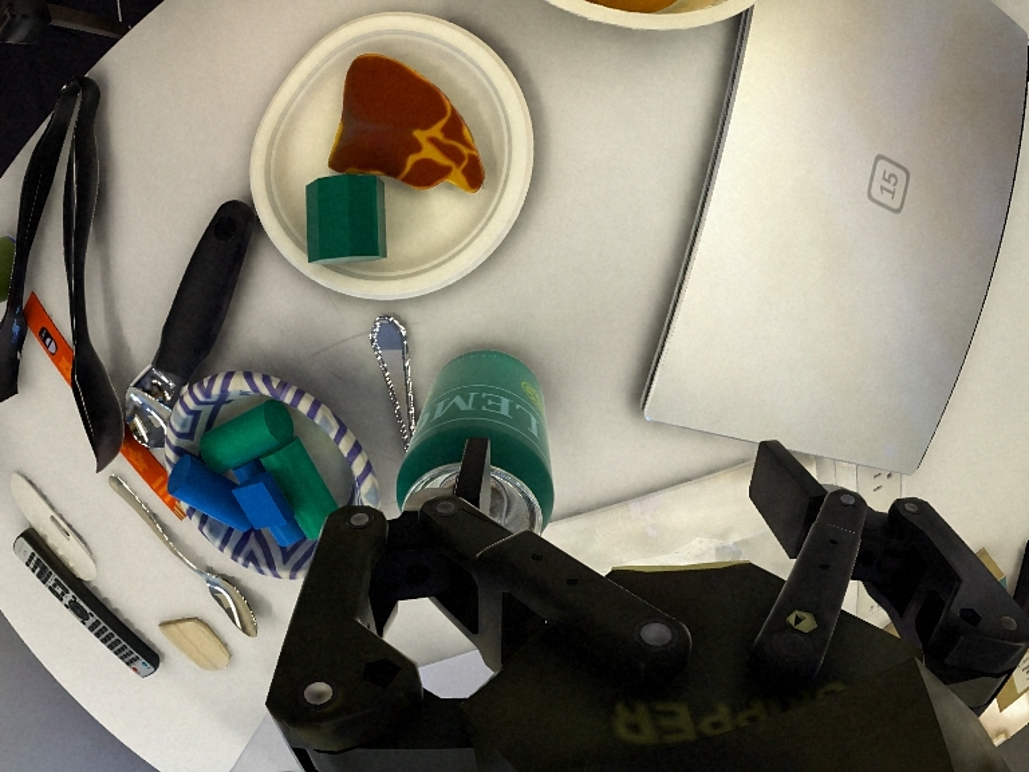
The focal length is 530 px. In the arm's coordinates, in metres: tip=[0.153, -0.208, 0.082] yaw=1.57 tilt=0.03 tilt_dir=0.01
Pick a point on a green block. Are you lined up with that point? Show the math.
Green block: at (354, 224)
Going straight down, the gripper lands at: (581, 338)
Error right in the picture ≈ -0.112 m
Error up in the picture ≈ 0.067 m
Picture right, in the arm's axes = (cos(yaw), sin(yaw)) = (cos(1.57), sin(1.57)) = (0.001, 1.000)
Picture up, in the arm's axes = (-sin(yaw), cos(yaw)) = (-1.000, 0.001)
Move = error right × picture right + error up × picture up = -0.112 × (0.001, 1.000) + 0.067 × (-1.000, 0.001) = (-0.067, -0.112) m
New position = tip + move = (0.153, -0.208) + (-0.067, -0.112) = (0.086, -0.320) m
Distance to move = √((-0.067)² + (-0.112)²) = 0.131 m
Lined up (within 0.02 m)? 0.131 ≥ 0.02, so no
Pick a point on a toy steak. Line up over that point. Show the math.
Toy steak: at (395, 117)
Going straight down, the gripper lands at: (581, 338)
Error right in the picture ≈ -0.097 m
Error up in the picture ≈ 0.119 m
Picture right, in the arm's axes = (cos(yaw), sin(yaw)) = (cos(1.57), sin(1.57)) = (0.001, 1.000)
Picture up, in the arm's axes = (-sin(yaw), cos(yaw)) = (-1.000, 0.001)
Move = error right × picture right + error up × picture up = -0.097 × (0.001, 1.000) + 0.119 × (-1.000, 0.001) = (-0.119, -0.097) m
New position = tip + move = (0.153, -0.208) + (-0.119, -0.097) = (0.034, -0.305) m
Distance to move = √((-0.119)² + (-0.097)²) = 0.154 m
Lined up before moving (within 0.02 m)? 0.154 ≥ 0.02, so no
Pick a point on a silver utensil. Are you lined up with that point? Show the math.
Silver utensil: at (237, 603)
Going straight down, the gripper lands at: (581, 338)
Error right in the picture ≈ -0.266 m
Error up in the picture ≈ -0.228 m
Picture right, in the arm's axes = (cos(yaw), sin(yaw)) = (cos(1.57), sin(1.57)) = (0.001, 1.000)
Picture up, in the arm's axes = (-sin(yaw), cos(yaw)) = (-1.000, 0.001)
Move = error right × picture right + error up × picture up = -0.266 × (0.001, 1.000) + (-0.228) × (-1.000, 0.001) = (0.228, -0.266) m
New position = tip + move = (0.153, -0.208) + (0.228, -0.266) = (0.381, -0.474) m
Distance to move = √(0.228² + (-0.266)²) = 0.350 m
Lined up (within 0.02 m)? 0.350 ≥ 0.02, so no
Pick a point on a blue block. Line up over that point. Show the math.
Blue block: at (261, 511)
Going straight down, the gripper lands at: (581, 338)
Error right in the picture ≈ -0.185 m
Error up in the picture ≈ -0.092 m
Picture right, in the arm's axes = (cos(yaw), sin(yaw)) = (cos(1.57), sin(1.57)) = (0.001, 1.000)
Picture up, in the arm's axes = (-sin(yaw), cos(yaw)) = (-1.000, 0.001)
Move = error right × picture right + error up × picture up = -0.185 × (0.001, 1.000) + (-0.092) × (-1.000, 0.001) = (0.092, -0.185) m
New position = tip + move = (0.153, -0.208) + (0.092, -0.185) = (0.245, -0.393) m
Distance to move = √(0.092² + (-0.185)²) = 0.207 m
Lined up before moving (within 0.02 m)? 0.207 ≥ 0.02, so no
